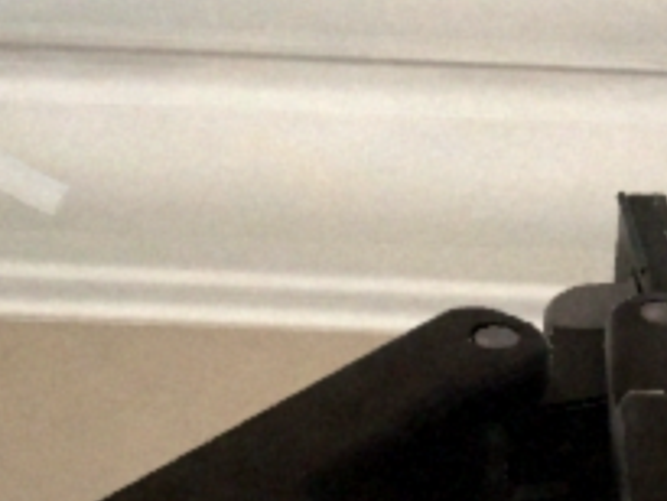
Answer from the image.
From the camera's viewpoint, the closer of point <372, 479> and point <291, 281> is point <372, 479>.
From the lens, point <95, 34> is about 20.1 cm away.
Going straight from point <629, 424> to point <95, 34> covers 13.7 cm.
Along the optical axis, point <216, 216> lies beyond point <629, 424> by 12.7 cm.
